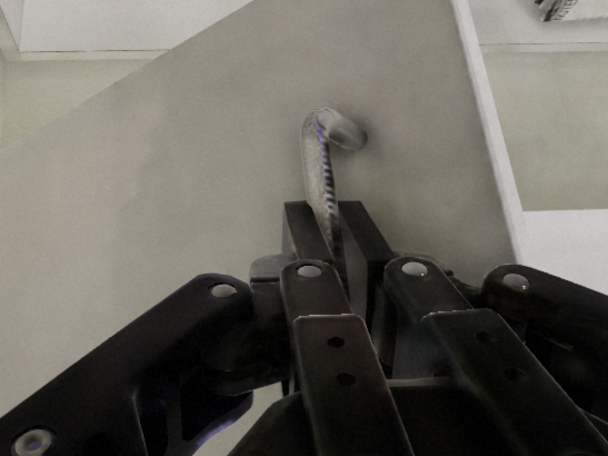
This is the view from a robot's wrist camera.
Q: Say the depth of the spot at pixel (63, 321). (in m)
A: ~0.263 meters
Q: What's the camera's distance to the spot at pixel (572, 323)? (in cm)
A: ~12.2 centimeters
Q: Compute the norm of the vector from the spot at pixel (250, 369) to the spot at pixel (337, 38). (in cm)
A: ~12.9 centimeters
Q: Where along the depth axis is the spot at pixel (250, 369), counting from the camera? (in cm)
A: ~12.8 centimeters
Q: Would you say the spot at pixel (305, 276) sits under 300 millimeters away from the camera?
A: yes
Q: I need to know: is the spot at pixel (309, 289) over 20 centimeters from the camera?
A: no
